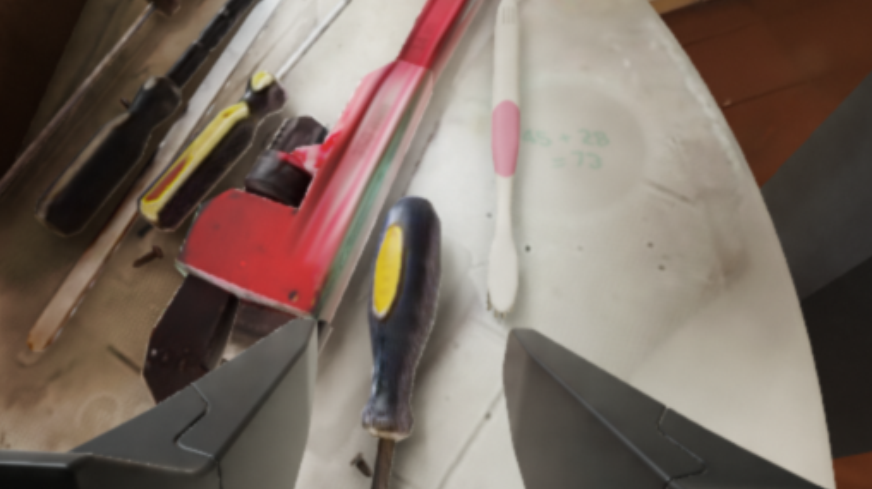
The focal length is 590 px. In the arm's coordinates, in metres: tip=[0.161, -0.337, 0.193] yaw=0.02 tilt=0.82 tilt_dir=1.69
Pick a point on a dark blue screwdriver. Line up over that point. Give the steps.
Dark blue screwdriver: pixel (409, 220)
Going straight down, the gripper lands at: (421, 444)
Error right in the picture ~ -0.005 m
Error up in the picture ~ 0.082 m
Picture right, in the arm's axes = (cos(yaw), sin(yaw)) = (cos(0.02), sin(0.02)) = (1.000, 0.020)
Picture up, in the arm's axes = (-sin(yaw), cos(yaw)) = (-0.020, 1.000)
Move = error right * picture right + error up * picture up = -0.005 * (1.000, 0.020) + 0.082 * (-0.020, 1.000) = (-0.007, 0.082) m
Goal = tip + move = (0.161, -0.337) + (-0.007, 0.082) = (0.154, -0.255) m
Distance to move = sqrt((-0.007)**2 + 0.082**2) = 0.082 m
Lined up to begin with (within 0.02 m)? 0.082 >= 0.02, so no
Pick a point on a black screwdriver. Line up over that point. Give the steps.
Black screwdriver: pixel (66, 201)
Going straight down, the gripper lands at: (421, 444)
Error right in the picture ~ -0.155 m
Error up in the picture ~ 0.097 m
Picture right, in the arm's axes = (cos(yaw), sin(yaw)) = (cos(0.02), sin(0.02)) = (1.000, 0.020)
Picture up, in the arm's axes = (-sin(yaw), cos(yaw)) = (-0.020, 1.000)
Move = error right * picture right + error up * picture up = -0.155 * (1.000, 0.020) + 0.097 * (-0.020, 1.000) = (-0.157, 0.094) m
Goal = tip + move = (0.161, -0.337) + (-0.157, 0.094) = (0.004, -0.243) m
Distance to move = sqrt((-0.157)**2 + 0.094**2) = 0.183 m
Lined up to begin with (within 0.02 m)? 0.183 >= 0.02, so no
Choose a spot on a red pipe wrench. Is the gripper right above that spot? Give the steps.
Red pipe wrench: pixel (230, 244)
Going straight down, the gripper lands at: (421, 444)
Error right in the picture ~ -0.077 m
Error up in the picture ~ 0.074 m
Picture right, in the arm's axes = (cos(yaw), sin(yaw)) = (cos(0.02), sin(0.02)) = (1.000, 0.020)
Picture up, in the arm's axes = (-sin(yaw), cos(yaw)) = (-0.020, 1.000)
Move = error right * picture right + error up * picture up = -0.077 * (1.000, 0.020) + 0.074 * (-0.020, 1.000) = (-0.078, 0.072) m
Goal = tip + move = (0.161, -0.337) + (-0.078, 0.072) = (0.083, -0.265) m
Distance to move = sqrt((-0.078)**2 + 0.072**2) = 0.106 m
Lined up (within 0.02 m)? 0.106 >= 0.02, so no
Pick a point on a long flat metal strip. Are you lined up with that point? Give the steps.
Long flat metal strip: pixel (170, 146)
Going straight down, the gripper lands at: (421, 444)
Error right in the picture ~ -0.122 m
Error up in the picture ~ 0.138 m
Picture right, in the arm's axes = (cos(yaw), sin(yaw)) = (cos(0.02), sin(0.02)) = (1.000, 0.020)
Picture up, in the arm's axes = (-sin(yaw), cos(yaw)) = (-0.020, 1.000)
Move = error right * picture right + error up * picture up = -0.122 * (1.000, 0.020) + 0.138 * (-0.020, 1.000) = (-0.125, 0.136) m
Goal = tip + move = (0.161, -0.337) + (-0.125, 0.136) = (0.036, -0.201) m
Distance to move = sqrt((-0.125)**2 + 0.136**2) = 0.185 m
Lined up (within 0.02 m)? 0.185 >= 0.02, so no
